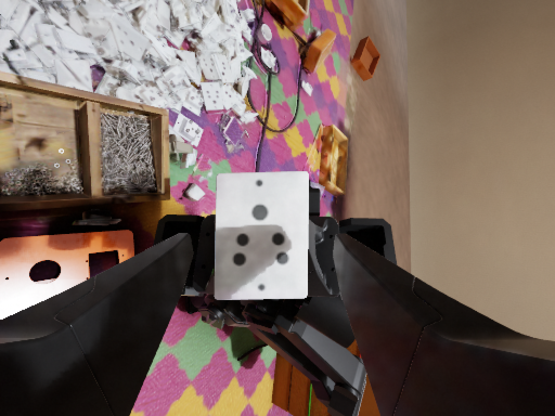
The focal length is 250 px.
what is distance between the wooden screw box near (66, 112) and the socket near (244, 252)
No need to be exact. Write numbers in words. Thirty-eight centimetres
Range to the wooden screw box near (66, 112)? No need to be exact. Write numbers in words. Thirty-four centimetres
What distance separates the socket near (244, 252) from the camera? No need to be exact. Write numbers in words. Eleven centimetres
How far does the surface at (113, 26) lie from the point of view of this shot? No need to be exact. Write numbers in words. Thirty-eight centimetres
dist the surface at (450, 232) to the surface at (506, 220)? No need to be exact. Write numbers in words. Thirty centimetres
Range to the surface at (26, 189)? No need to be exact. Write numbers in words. Thirty-two centimetres
